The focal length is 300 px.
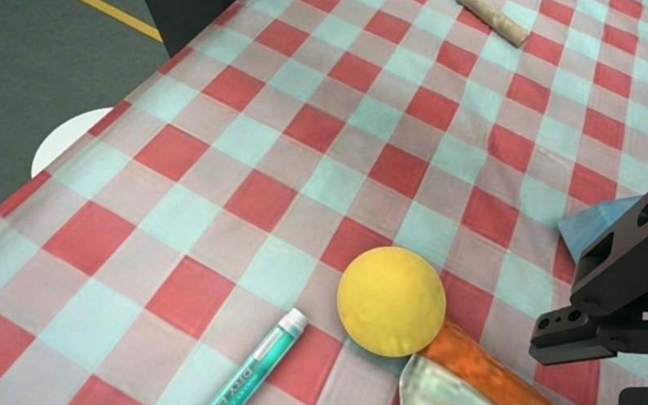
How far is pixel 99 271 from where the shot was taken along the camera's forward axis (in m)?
0.193

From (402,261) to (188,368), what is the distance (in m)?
0.141

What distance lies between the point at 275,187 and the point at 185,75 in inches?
5.41

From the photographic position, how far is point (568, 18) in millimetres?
372

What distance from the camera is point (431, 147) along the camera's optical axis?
0.263 metres

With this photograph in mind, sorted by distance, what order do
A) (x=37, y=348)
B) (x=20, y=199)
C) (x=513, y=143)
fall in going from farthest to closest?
(x=513, y=143)
(x=20, y=199)
(x=37, y=348)

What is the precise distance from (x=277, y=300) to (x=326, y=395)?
0.212ft

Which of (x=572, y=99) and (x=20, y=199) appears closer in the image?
(x=20, y=199)

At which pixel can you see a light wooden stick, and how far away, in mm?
[499, 19], 337 mm

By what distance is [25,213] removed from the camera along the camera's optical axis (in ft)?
0.679

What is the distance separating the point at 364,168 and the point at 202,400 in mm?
194

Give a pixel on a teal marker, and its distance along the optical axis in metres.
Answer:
(273, 353), 0.166 metres

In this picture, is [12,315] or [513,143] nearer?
[12,315]

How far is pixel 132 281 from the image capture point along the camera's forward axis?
0.192m

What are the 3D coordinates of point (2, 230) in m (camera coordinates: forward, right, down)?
(0.200, -0.211, 0.020)

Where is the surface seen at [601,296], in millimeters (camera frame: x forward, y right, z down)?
(96, 95, 32)

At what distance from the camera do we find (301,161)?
24.5 cm

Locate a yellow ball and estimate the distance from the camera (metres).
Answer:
(388,286), 0.145 metres

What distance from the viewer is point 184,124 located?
0.824 feet

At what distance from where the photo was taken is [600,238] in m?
0.107
